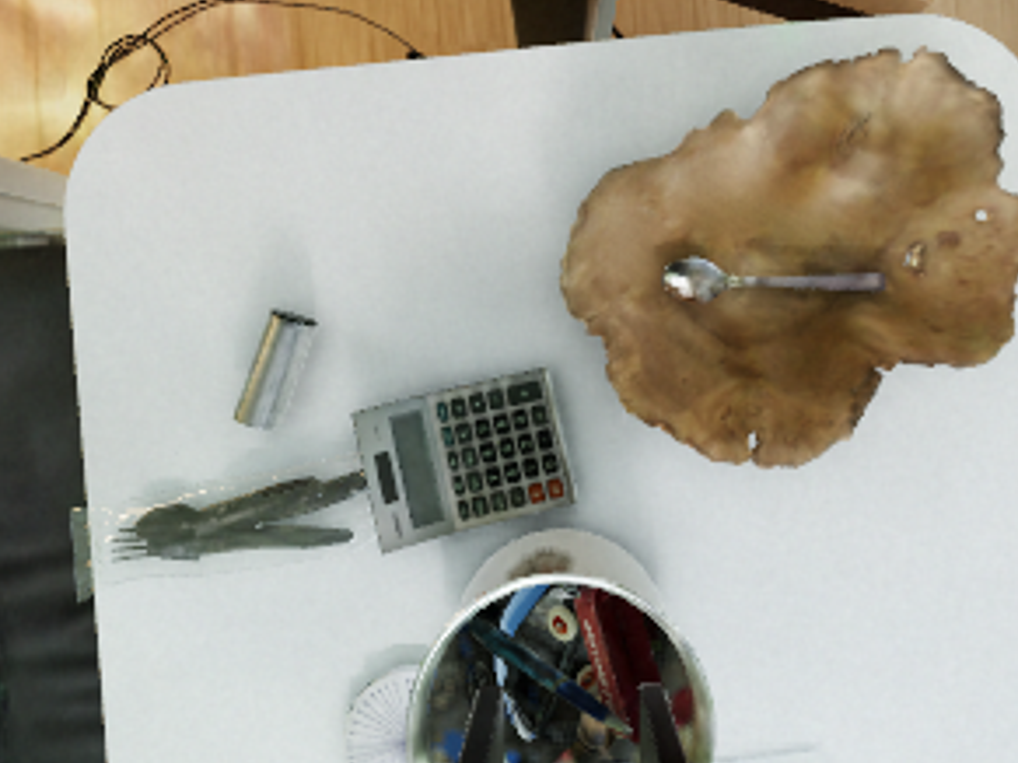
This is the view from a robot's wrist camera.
Edge to edge, how wide is the brown wooden bowl?
(1) 15 inches (2) 29 inches (3) 8 inches
Answer: 3
Edge to edge, how wide is the grey calculator?
(1) 6 inches (2) 3 inches (3) 10 inches (4) 18 inches
Answer: 1
gripper aperture needed for the grey plastic cutlery?
(1) 7 inches (2) 4 inches (3) 3 inches (4) 12 inches
Answer: 3
